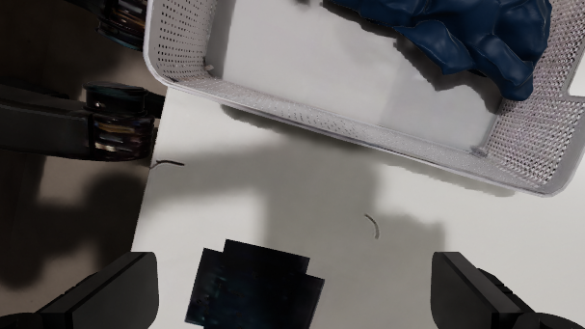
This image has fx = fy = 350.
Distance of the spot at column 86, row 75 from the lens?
approx. 1097mm
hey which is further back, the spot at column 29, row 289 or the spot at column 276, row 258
the spot at column 29, row 289
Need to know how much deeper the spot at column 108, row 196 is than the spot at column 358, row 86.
approx. 811mm
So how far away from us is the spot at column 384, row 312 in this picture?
approx. 448mm
